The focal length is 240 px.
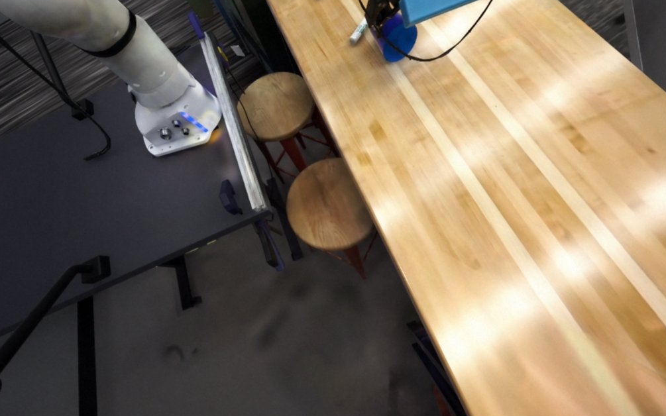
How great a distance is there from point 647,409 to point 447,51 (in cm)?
62.2

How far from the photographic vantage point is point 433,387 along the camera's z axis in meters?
1.142

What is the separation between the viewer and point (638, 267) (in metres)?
0.377

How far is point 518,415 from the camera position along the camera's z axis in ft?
1.141

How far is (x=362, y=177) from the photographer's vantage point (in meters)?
0.493

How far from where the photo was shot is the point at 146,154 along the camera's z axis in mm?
653

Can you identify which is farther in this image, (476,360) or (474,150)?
(474,150)

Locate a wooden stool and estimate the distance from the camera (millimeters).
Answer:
(272,109), 987 millimeters

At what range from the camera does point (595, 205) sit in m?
0.412

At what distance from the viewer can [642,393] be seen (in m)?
0.335

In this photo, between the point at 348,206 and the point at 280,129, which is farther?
the point at 280,129

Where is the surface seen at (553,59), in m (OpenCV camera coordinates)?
(0.462, -0.312, 0.505)

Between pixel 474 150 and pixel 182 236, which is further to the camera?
pixel 182 236

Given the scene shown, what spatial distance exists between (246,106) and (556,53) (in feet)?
3.217

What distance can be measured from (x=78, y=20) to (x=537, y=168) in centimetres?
74.8

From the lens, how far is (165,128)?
0.574m

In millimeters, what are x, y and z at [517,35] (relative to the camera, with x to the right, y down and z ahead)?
(409, -384, 536)

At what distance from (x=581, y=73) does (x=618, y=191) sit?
0.254 meters
